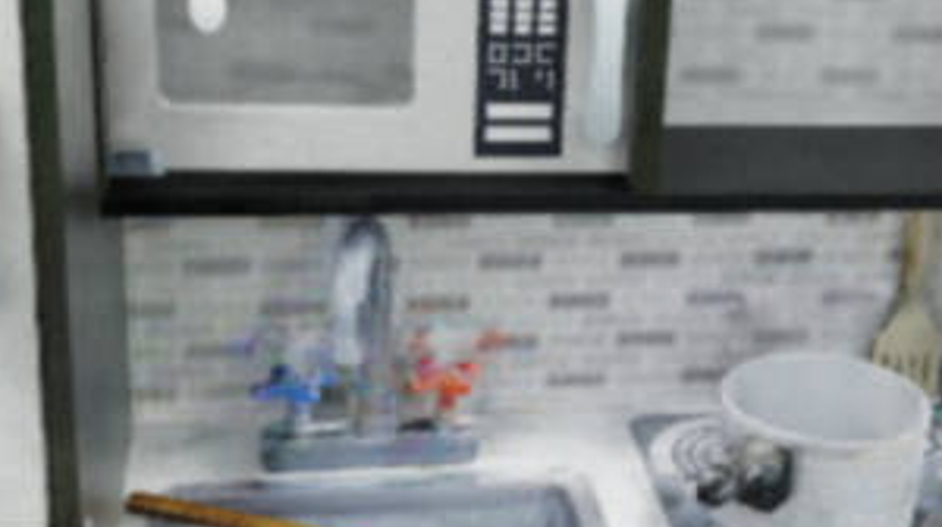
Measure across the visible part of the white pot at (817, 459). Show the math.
Actual size ~ 11.6 cm
Opposite edges: (716, 444), (919, 484)
Size in the image = sqrt((919 - 716)**2 + (484 - 444)**2) = 207 px
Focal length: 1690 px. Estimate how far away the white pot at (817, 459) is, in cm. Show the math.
Depth = focal length * actual size / size in the image = 1690 * 11.6 / 207 = 94.7 cm
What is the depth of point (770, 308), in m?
1.12
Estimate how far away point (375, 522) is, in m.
1.00
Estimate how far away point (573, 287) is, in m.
1.08
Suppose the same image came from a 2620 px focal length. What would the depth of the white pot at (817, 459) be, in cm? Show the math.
Depth = focal length * actual size / size in the image = 2620 * 11.6 / 207 = 146.8 cm
